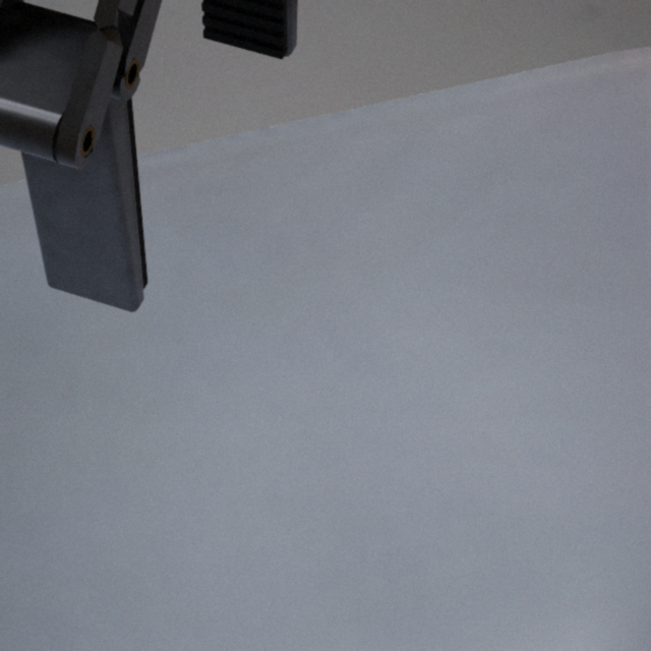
distance camera point <16, 52>

It's roughly 0.437 m from the lens.

Can you estimate how far point <295, 7> is from point <101, 205>?

Around 0.094 m, point to point.

Looking at this photo, what's the depth of point <68, 182>?

0.470 m from the camera.

From the camera, how far is point <97, 54>?

It's 0.425 m away.

Straight-line distance, point <97, 54> to point <61, 190>?

Looks like 0.054 m.

the camera and point <61, 190> more than 0.2 m apart?

Yes.

